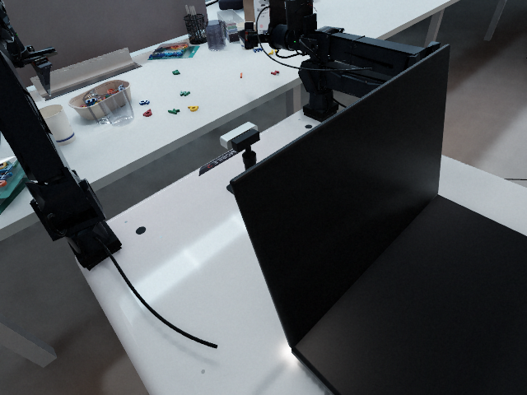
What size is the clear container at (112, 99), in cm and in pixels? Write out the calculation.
True size ≈ 10.6 cm
Opposite edges: (90, 113), (128, 98)
Apparent size = √((128 - 90)² + (113 - 98)²) = 41 px
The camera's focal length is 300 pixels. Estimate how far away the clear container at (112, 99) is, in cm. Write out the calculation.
Depth = focal length × true size / apparent size = 300 × 10.6 / 41 = 77.6 cm
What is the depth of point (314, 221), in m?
0.328
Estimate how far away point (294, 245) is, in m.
0.317
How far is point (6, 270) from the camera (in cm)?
146.0
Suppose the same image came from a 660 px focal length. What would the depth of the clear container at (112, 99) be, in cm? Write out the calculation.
Depth = focal length × true size / apparent size = 660 × 10.6 / 41 = 170.6 cm
